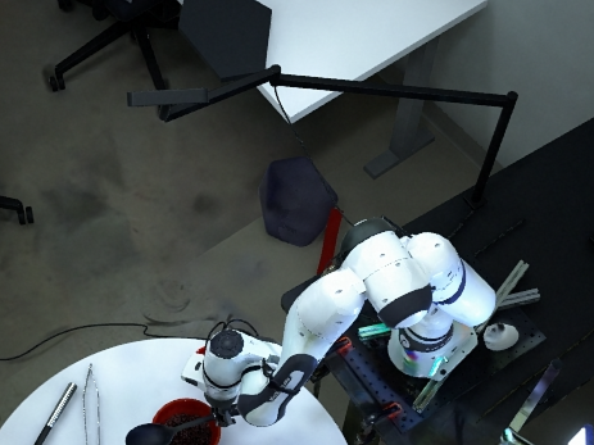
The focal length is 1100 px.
### If you measured straight from pixel [244, 227] to pixel [289, 272] with a ruler, what would you get? [metres] Format: JSON
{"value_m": 0.24}

### If you measured straight from the black serving spoon at [150, 441] to the slotted spatula at [62, 405] with a ruler, what would you get? [metres] Format: JSON
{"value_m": 0.27}

### If you measured straight from the red bowl at [184, 404] to pixel [304, 207] with a ruler, what would you get? [metres] Format: JSON
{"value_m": 1.23}

### If you measured straight from pixel [429, 216] to pixel [362, 190] with a ruler, what would you get? [metres] Format: JSON
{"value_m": 1.02}

### If you measured straight from pixel [379, 268] to pixel [504, 373] with a ruler, what would you get? [metres] Format: JSON
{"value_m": 0.79}

### What's the distance to the slotted spatula at [62, 405] from the camera position? [metres] Format: JSON
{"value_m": 2.62}

